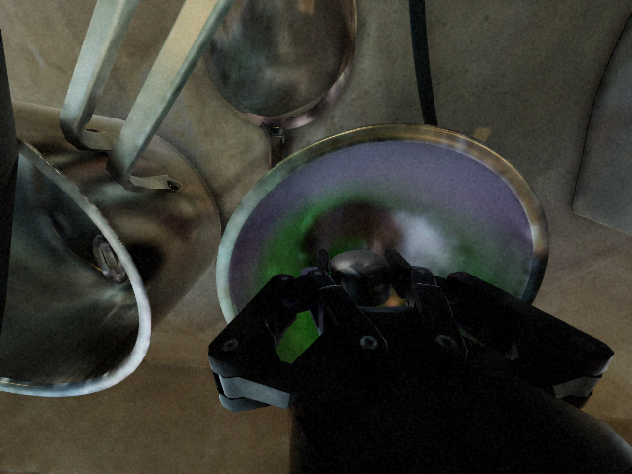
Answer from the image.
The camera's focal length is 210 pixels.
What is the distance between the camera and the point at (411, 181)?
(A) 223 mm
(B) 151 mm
(B)
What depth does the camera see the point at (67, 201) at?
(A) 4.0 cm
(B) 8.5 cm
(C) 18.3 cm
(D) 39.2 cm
(C)
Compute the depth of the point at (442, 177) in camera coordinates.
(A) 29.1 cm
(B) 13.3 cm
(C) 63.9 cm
(B)
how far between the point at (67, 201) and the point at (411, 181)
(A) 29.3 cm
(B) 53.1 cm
(A)
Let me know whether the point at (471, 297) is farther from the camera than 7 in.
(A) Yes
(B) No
(B)
